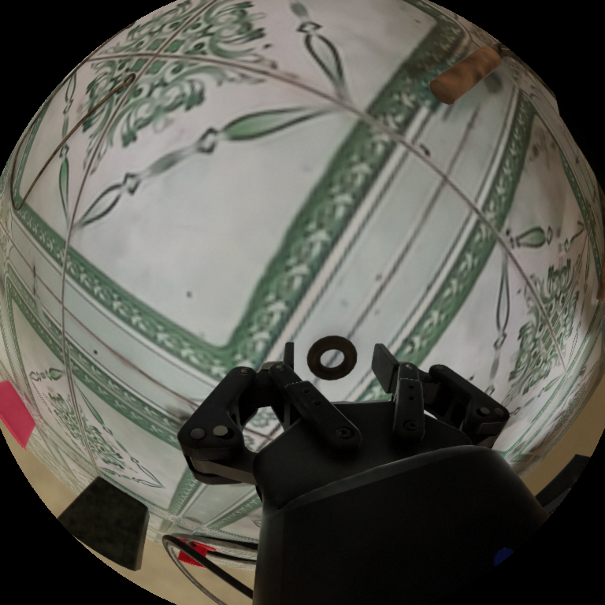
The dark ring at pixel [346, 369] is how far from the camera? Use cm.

The z-distance from the camera to the dark ring at pixel [346, 369] is 17.1 centimetres.

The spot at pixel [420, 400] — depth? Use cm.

Measured from the camera, the spot at pixel [420, 400] is 7.9 centimetres away.

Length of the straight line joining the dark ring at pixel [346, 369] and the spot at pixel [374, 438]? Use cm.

The dark ring at pixel [346, 369] and the spot at pixel [374, 438] sit about 10.4 centimetres from each other.

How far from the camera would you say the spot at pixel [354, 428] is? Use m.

The camera is separated from the spot at pixel [354, 428] by 0.066 metres.

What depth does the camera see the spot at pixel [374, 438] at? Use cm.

In this image, the depth of the spot at pixel [374, 438] is roughly 6.8 centimetres.

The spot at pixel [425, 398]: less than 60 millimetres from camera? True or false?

False.

